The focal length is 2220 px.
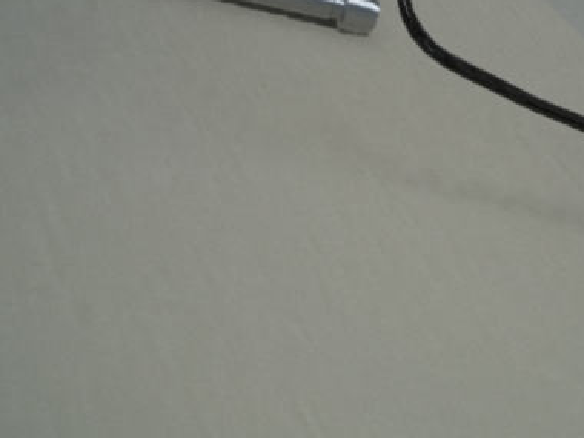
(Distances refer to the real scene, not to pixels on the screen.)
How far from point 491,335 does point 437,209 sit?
0.166 feet

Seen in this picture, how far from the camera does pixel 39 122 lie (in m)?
0.397

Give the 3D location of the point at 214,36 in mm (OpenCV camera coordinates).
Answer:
(-16, -39, 470)

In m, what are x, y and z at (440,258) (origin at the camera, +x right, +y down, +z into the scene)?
(0.026, 0.007, 0.394)

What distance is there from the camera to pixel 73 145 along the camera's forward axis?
1.285ft

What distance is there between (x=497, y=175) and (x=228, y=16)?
0.078m

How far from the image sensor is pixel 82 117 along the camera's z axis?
1.328ft

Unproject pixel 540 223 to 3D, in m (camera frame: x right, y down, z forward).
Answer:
(0.048, 0.001, 0.425)

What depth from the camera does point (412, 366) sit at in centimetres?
35.0

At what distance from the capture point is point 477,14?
545 mm

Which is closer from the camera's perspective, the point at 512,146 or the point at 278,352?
the point at 278,352

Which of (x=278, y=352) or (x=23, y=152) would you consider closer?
(x=278, y=352)

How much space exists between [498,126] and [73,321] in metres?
0.164

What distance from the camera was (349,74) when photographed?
18.63 inches

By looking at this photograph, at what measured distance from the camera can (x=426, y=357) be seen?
1.163 feet

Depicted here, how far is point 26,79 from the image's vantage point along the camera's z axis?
41.4cm

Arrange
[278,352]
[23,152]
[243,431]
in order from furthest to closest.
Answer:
[23,152] → [278,352] → [243,431]

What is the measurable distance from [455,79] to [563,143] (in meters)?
0.032

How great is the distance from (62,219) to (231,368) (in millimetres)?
47

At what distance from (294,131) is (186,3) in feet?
0.214

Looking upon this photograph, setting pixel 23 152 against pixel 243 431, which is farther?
pixel 23 152

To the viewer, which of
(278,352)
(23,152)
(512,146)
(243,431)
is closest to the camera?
(243,431)

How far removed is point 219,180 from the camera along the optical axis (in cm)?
39.7
